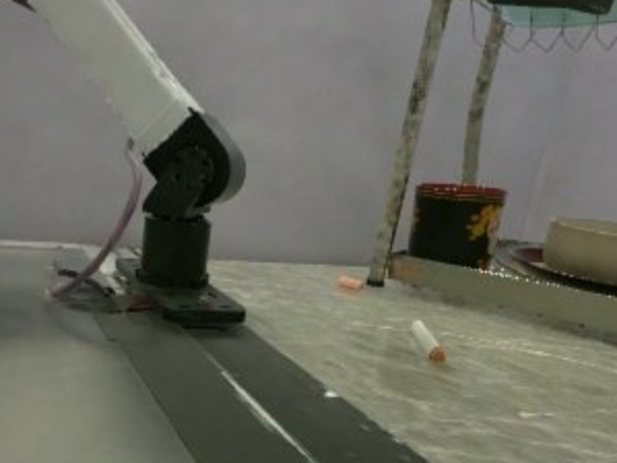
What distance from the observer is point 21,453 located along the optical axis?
213 mm

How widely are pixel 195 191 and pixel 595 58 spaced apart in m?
0.903

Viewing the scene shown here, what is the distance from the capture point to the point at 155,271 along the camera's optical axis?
482 mm

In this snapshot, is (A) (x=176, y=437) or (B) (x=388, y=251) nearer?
(A) (x=176, y=437)

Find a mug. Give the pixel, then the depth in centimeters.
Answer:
(442, 224), 74.4 centimeters

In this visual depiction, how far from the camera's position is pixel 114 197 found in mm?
763

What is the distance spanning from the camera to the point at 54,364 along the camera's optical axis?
314mm

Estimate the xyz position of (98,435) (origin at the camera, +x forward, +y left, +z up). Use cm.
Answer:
(24.2, 9.9, -9.5)

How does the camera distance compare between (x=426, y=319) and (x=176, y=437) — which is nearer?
(x=176, y=437)

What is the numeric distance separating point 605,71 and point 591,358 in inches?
27.17

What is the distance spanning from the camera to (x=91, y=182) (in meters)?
0.744

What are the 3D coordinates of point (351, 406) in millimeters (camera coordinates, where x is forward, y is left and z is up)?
(340, -24, -105)

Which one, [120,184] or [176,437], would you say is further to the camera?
[120,184]

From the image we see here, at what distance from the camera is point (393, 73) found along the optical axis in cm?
96.5

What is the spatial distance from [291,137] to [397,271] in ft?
0.866

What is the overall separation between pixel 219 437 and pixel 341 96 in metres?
0.730

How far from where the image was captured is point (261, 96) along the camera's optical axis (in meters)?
0.854

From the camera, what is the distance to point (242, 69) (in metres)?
0.833
